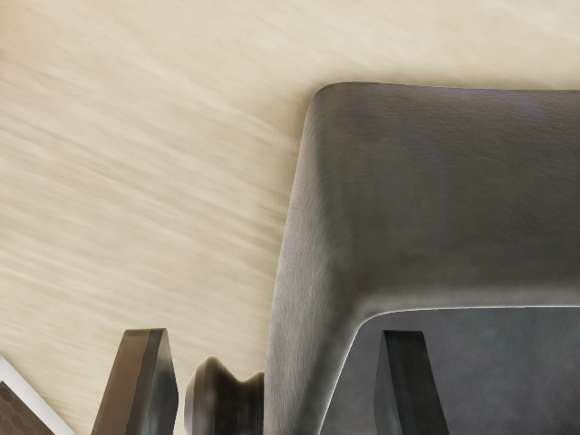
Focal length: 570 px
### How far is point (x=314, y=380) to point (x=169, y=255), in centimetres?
8.2 cm or so.

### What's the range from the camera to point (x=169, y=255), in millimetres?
Somewhere near 151 mm.

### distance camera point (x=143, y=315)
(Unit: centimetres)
16.4 cm.

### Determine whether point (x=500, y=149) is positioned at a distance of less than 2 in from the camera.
nope

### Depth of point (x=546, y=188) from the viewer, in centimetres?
8.6 cm, roughly.

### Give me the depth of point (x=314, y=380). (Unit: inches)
Somewhere near 3.1 in.

